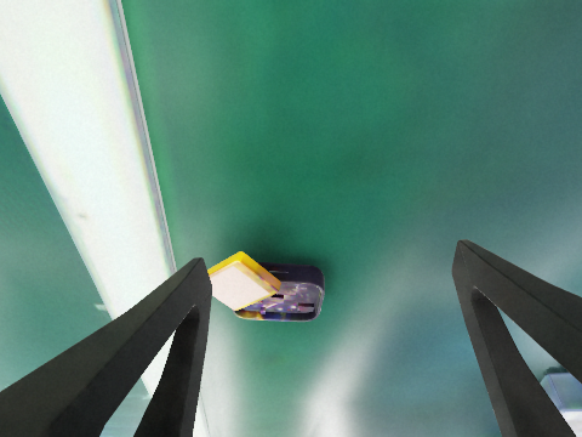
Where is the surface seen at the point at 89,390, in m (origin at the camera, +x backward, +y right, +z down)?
(-0.062, -0.033, 0.028)

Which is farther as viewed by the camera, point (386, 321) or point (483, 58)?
point (386, 321)

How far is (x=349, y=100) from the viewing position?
0.131 meters

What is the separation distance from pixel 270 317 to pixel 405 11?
0.548ft

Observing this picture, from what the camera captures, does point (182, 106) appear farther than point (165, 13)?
Yes

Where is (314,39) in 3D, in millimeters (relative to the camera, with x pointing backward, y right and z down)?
(-117, 8, -57)

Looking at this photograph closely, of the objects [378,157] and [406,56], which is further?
[378,157]

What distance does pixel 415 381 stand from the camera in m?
0.317

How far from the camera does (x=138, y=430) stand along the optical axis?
0.312 ft

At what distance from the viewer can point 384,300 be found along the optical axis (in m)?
0.225

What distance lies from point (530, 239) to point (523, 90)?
0.288 feet

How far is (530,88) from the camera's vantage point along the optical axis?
125 millimetres

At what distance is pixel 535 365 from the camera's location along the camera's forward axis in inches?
11.39

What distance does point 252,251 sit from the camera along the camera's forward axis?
0.194m

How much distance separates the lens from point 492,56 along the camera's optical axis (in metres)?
0.118

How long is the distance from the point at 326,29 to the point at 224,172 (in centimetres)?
7.0

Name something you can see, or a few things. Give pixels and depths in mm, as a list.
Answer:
- black circuit board case [234,287]: 174 mm

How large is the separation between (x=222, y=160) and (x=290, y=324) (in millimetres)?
138
